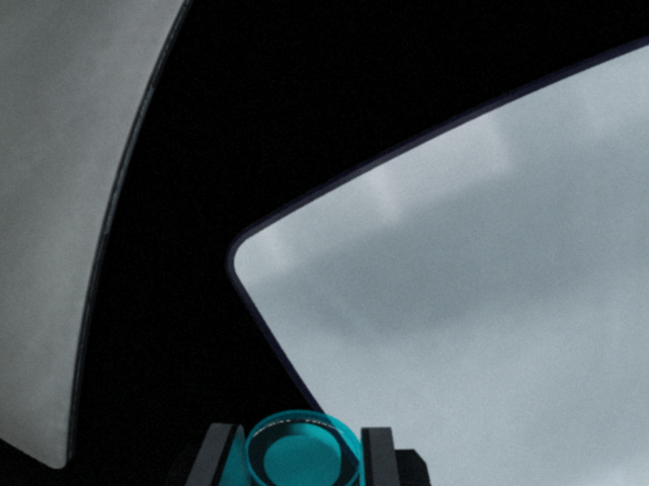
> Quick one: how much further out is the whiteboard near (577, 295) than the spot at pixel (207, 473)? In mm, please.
Approximately 70 mm
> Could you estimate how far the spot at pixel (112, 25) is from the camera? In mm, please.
Approximately 127 mm
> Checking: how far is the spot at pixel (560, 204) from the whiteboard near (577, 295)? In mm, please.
Approximately 36 mm
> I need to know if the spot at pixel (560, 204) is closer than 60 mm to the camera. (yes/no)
No
